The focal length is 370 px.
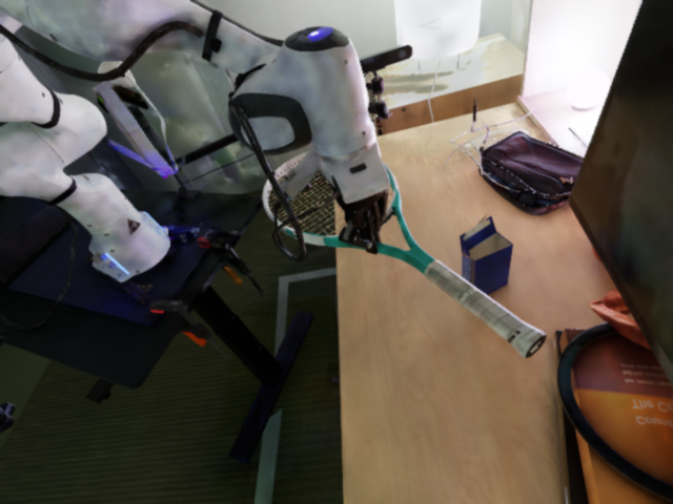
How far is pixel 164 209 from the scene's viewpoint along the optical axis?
117.0 centimetres

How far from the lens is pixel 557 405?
1.728 feet

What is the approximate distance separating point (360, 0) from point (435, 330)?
5.258 ft

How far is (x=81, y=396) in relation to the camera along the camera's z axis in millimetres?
1725

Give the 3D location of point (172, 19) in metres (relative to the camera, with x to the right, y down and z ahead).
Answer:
(-0.205, -0.291, 0.460)

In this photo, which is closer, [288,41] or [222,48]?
[288,41]

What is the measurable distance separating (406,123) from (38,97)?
1.079 metres

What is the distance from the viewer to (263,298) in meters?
1.844

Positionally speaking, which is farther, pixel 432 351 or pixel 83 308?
pixel 83 308

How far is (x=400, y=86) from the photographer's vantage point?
1.418 metres

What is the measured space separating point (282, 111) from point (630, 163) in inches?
15.61

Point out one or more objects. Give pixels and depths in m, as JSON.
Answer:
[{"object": "racket", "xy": [480, 306], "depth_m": 0.508}, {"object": "blue bandage box", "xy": [480, 251], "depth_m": 0.644}]

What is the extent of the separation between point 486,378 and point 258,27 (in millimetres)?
1786

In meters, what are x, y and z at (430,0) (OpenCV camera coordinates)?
(0.284, -0.760, 1.109)

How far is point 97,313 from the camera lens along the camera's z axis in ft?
3.023

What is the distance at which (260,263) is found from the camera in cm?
202.7

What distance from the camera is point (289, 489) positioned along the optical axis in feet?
4.057

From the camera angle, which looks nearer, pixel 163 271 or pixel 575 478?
pixel 575 478
